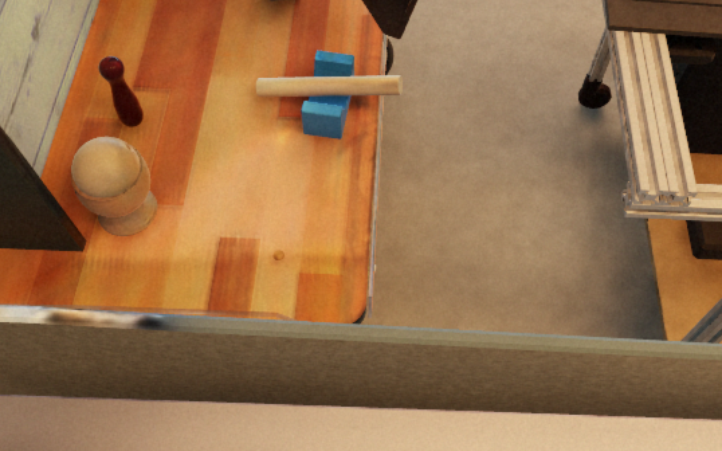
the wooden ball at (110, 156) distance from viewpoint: 51.6 cm
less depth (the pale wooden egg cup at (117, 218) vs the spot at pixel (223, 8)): the pale wooden egg cup at (117, 218)
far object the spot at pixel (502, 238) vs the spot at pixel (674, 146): the spot at pixel (502, 238)
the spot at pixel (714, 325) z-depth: 73.7 cm
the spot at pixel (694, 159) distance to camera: 104.0 cm
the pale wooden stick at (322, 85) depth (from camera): 60.1 cm
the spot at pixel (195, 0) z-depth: 68.6 cm
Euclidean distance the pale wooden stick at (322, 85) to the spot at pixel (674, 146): 26.6 cm
